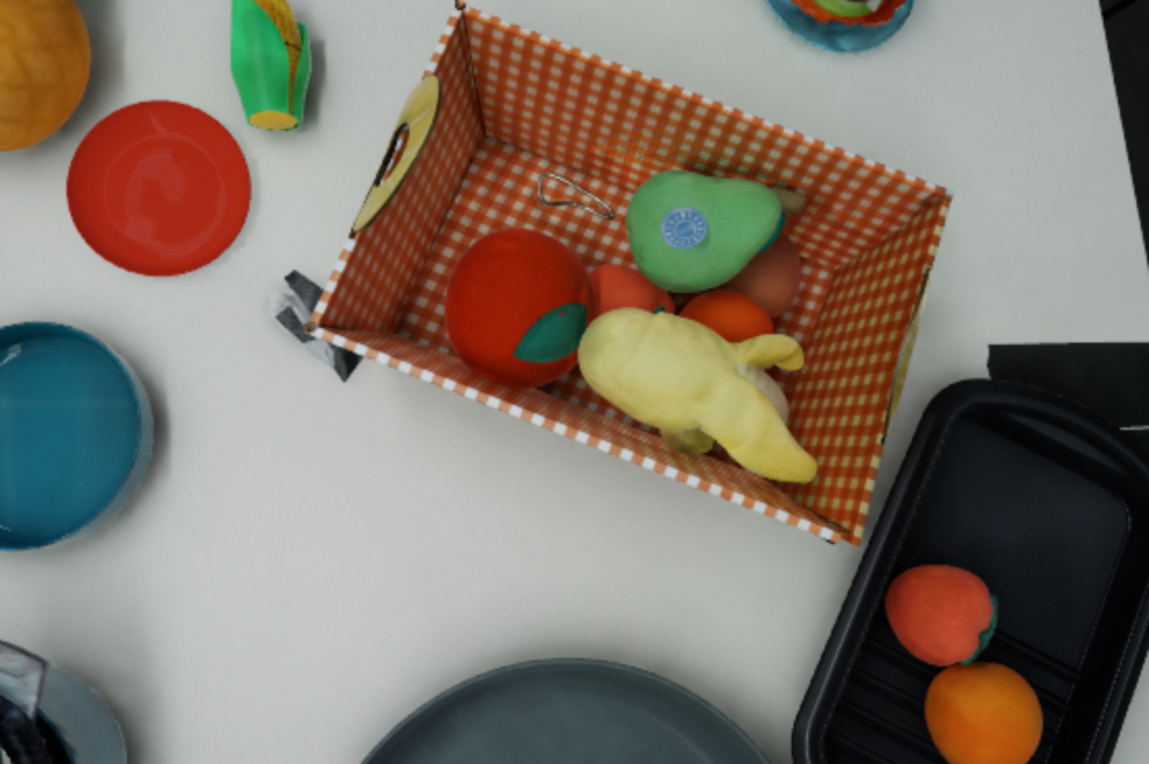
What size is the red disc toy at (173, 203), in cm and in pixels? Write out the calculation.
Real span ≈ 9.9 cm
Endpoints: (95, 125), (223, 253)
Span in the image = sqrt((223 - 95)^2 + (253 - 125)^2) = 181 px
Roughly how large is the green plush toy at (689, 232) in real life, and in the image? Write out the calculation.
Real span ≈ 7.6 cm
Endpoints: (625, 223), (772, 244)
Span in the image = sqrt((772 - 625)^2 + (244 - 223)^2) = 148 px
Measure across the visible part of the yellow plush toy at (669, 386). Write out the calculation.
Real span ≈ 10.7 cm
Endpoints: (582, 370), (789, 409)
Span in the image = sqrt((789 - 582)^2 + (409 - 370)^2) = 211 px
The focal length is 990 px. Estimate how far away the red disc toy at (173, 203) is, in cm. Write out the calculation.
Distance = focal length * real span / span in the image = 990 * 9.9 / 181 = 54.1 cm
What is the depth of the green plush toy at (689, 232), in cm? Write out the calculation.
Distance = focal length * real span / span in the image = 990 * 7.6 / 148 = 50.8 cm
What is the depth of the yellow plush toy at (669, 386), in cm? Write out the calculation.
Distance = focal length * real span / span in the image = 990 * 10.7 / 211 = 50.2 cm
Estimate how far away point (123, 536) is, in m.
0.513
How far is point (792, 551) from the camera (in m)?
0.538
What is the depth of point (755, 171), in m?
0.509
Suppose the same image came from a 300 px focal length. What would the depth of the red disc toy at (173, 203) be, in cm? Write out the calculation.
Distance = focal length * real span / span in the image = 300 * 9.9 / 181 = 16.4 cm
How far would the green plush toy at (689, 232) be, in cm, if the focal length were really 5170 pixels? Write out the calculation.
Distance = focal length * real span / span in the image = 5170 * 7.6 / 148 = 265.5 cm
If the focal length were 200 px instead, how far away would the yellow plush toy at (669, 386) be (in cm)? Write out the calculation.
Distance = focal length * real span / span in the image = 200 * 10.7 / 211 = 10.1 cm
